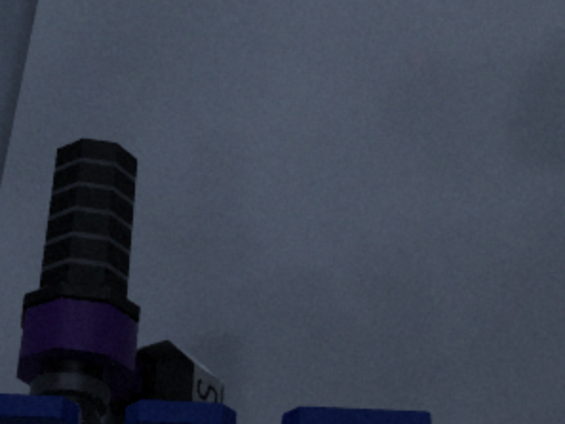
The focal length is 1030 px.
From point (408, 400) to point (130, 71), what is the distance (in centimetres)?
26.6

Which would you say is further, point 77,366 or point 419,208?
point 419,208

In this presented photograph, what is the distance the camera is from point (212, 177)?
479mm

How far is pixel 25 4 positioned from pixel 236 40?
0.221m

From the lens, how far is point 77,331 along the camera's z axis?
25.0 centimetres

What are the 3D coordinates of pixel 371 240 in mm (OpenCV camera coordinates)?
(35, 11, 412)

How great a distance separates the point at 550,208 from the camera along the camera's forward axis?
0.378 metres

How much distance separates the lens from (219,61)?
1.699 ft

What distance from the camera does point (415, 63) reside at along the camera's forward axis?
1.468 feet

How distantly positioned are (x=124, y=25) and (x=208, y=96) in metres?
0.100

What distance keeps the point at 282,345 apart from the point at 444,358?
6.9 cm

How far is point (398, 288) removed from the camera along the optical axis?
0.394 m

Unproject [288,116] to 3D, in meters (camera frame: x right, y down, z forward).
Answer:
(0.003, -0.043, 0.472)

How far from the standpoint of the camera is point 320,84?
0.472 meters

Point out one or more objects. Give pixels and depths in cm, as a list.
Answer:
- grip [103, 185]: 27.8 cm

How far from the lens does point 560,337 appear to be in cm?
35.1

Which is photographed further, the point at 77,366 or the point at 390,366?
the point at 390,366

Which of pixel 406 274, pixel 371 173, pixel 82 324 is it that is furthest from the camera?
pixel 371 173
